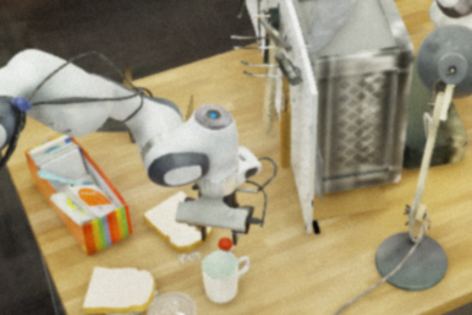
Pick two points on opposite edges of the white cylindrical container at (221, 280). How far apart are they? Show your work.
Real size: about 10.4 cm
Endpoints: (216, 302), (228, 251)
Size in pixels = sqrt((228 - 216)^2 + (302 - 251)^2) = 52 px
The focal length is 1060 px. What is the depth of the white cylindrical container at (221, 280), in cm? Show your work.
Depth = focal length * real size / size in pixels = 1060 * 10.4 / 52 = 212.0 cm
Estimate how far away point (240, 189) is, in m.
2.04
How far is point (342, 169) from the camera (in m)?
2.32
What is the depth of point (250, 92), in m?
2.59
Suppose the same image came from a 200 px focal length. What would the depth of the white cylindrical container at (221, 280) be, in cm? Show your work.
Depth = focal length * real size / size in pixels = 200 * 10.4 / 52 = 40.0 cm
